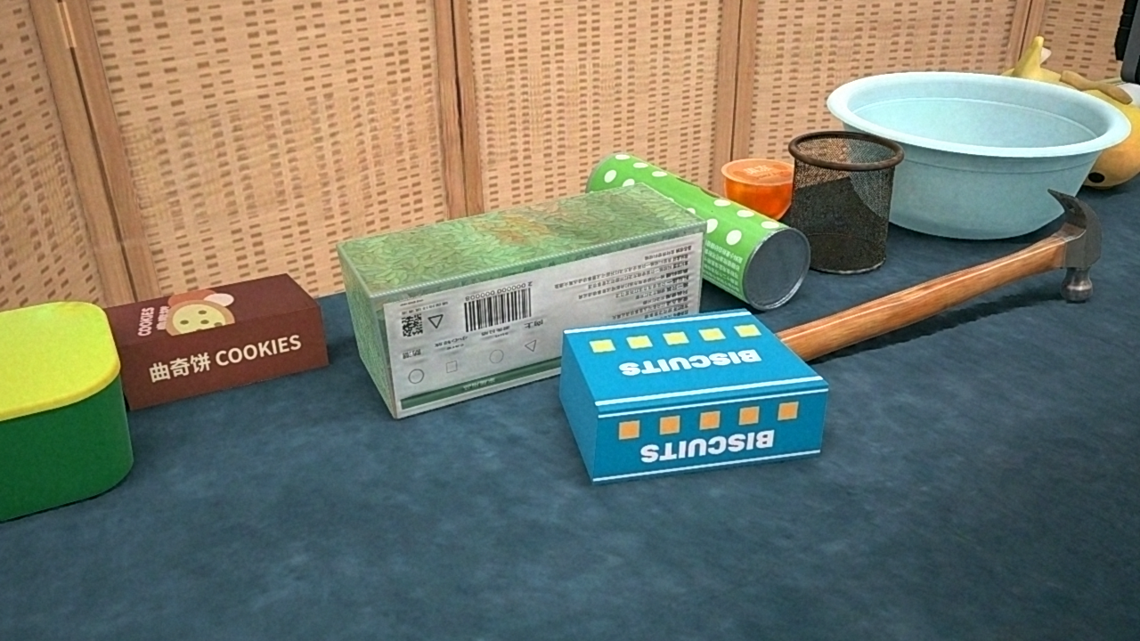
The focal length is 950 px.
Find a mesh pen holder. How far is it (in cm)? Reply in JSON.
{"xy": [827, 255], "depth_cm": 81.9}
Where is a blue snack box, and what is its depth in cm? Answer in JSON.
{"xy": [688, 369], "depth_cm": 58.6}
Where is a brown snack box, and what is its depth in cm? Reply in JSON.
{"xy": [163, 337], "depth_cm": 63.7}
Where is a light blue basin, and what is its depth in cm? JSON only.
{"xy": [953, 131], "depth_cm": 102.1}
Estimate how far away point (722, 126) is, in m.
1.529
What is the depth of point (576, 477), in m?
0.579
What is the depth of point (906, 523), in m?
0.538
